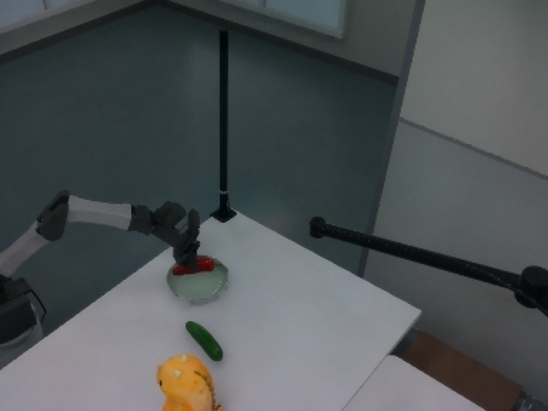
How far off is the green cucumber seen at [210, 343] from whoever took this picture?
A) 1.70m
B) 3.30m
A
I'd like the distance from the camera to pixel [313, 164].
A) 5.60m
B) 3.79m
B
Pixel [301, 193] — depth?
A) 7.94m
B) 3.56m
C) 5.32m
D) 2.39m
B
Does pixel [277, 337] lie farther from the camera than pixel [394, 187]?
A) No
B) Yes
A
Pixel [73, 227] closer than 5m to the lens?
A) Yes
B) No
A
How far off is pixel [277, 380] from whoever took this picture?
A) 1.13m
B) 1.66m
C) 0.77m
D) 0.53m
B
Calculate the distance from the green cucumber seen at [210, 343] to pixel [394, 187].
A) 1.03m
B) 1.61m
A
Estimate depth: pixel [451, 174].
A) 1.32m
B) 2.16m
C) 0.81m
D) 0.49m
B
